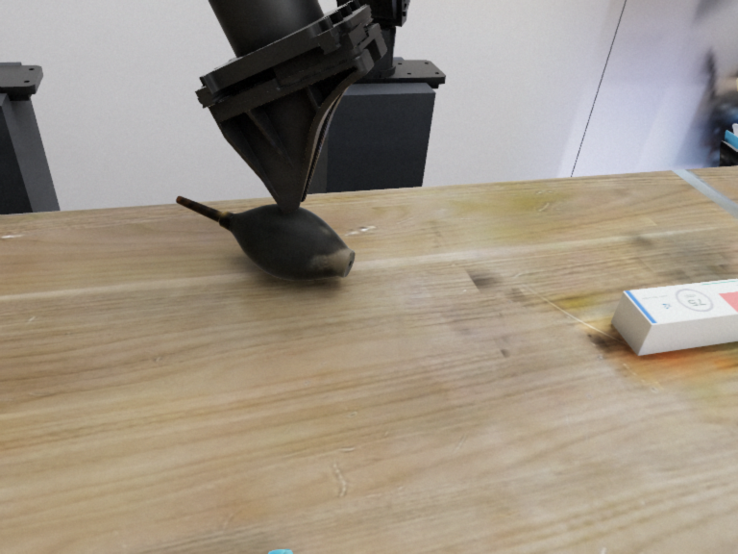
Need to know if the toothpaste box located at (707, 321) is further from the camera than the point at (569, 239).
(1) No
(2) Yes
1
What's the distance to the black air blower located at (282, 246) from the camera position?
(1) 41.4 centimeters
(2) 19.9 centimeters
1
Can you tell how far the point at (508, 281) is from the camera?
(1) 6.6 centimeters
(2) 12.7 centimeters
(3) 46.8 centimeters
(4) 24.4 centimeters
3
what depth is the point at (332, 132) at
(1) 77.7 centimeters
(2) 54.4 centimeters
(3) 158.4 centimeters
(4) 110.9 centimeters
1
